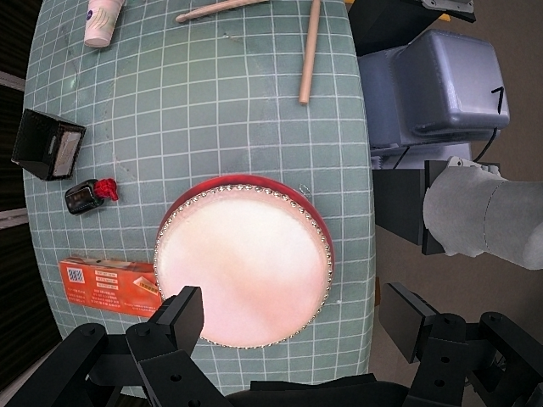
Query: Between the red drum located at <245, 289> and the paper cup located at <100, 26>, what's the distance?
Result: Straight line: 49.6 centimeters.
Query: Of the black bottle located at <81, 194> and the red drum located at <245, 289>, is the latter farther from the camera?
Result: No
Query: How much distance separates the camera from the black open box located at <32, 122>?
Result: 32.6 centimeters, roughly.
